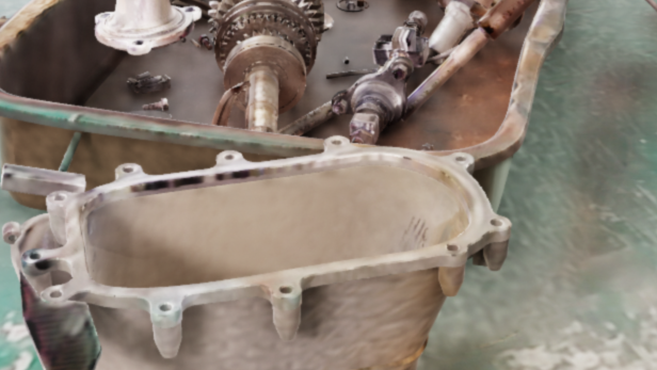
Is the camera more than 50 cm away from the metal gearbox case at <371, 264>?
yes

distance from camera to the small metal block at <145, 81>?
134.7 cm

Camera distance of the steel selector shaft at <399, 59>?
125.8 cm

